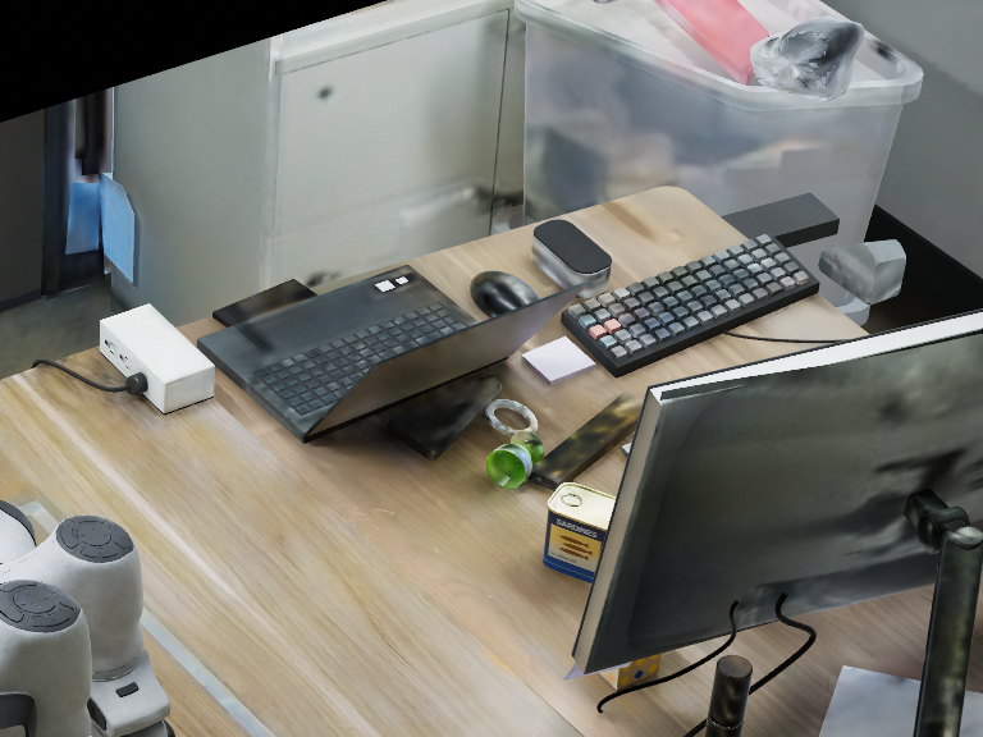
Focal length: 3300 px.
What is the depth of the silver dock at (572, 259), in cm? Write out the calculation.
True span ≈ 12.0 cm
Endpoints: (535, 227), (606, 289)
Span in pixels = √((606 - 535)² + (289 - 227)²) = 94 px
Depth = focal length × true span / span in pixels = 3300 × 12.0 / 94 = 421.3 cm
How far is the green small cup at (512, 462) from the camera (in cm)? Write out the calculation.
True span ≈ 7.1 cm
Endpoints: (494, 481), (538, 437)
Span in pixels = √((538 - 494)² + (481 - 437)²) = 62 px
Depth = focal length × true span / span in pixels = 3300 × 7.1 / 62 = 377.9 cm
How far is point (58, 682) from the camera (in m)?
2.490
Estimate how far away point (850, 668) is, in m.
3.476
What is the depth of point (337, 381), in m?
3.794
